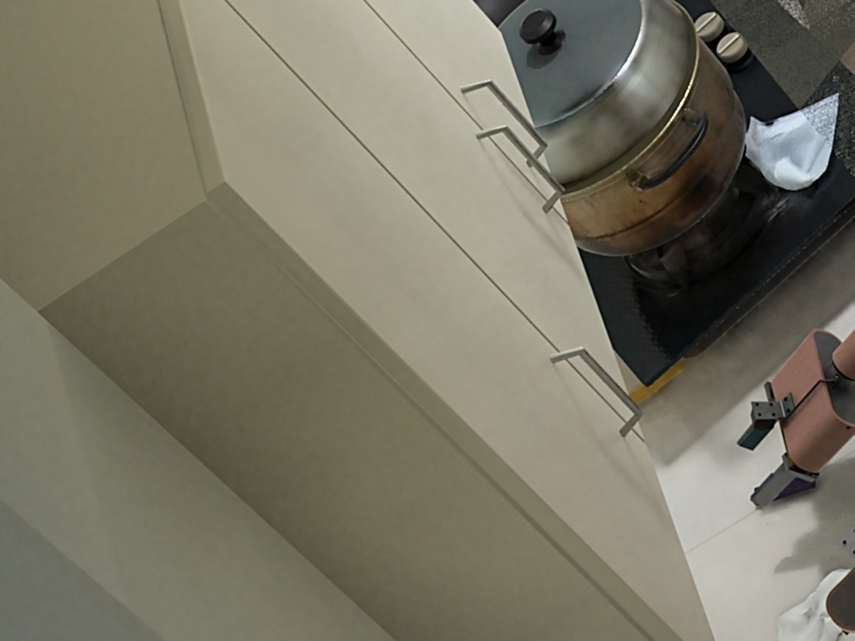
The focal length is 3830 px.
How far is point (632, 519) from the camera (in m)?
3.244
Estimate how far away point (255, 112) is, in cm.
292.4
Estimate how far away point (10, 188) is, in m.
2.902
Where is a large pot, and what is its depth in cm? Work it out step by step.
Position in the image: (655, 184)
Edge pixels: (606, 255), (714, 55)
Size in the image = √((714 − 606)² + (255 − 55)²) = 227 px
True size ≈ 26.3 cm
Depth = focal length × true size ÷ size in the image = 3830 × 26.3 ÷ 227 = 443.7 cm
